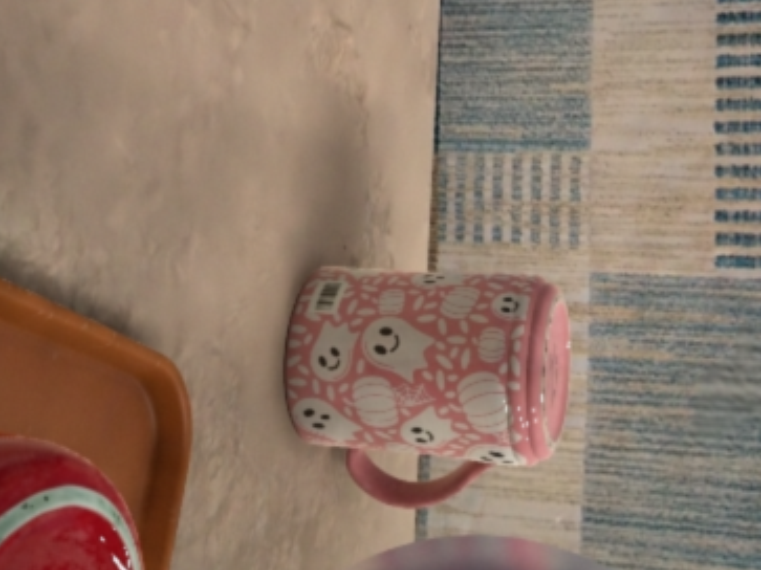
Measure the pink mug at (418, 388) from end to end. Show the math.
True size ≈ 13.5 cm
Edges: (283, 384), (567, 394)
Size in pixels = sqrt((567 - 283)^2 + (394 - 384)^2) = 284 px
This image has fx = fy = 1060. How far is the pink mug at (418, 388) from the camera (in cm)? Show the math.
Depth = focal length * true size / size in pixels = 1060 * 13.5 / 284 = 50.4 cm
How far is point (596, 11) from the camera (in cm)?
74.6
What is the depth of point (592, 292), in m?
0.72
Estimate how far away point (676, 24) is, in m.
0.73
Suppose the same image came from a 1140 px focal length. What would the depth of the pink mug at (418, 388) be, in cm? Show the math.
Depth = focal length * true size / size in pixels = 1140 * 13.5 / 284 = 54.2 cm
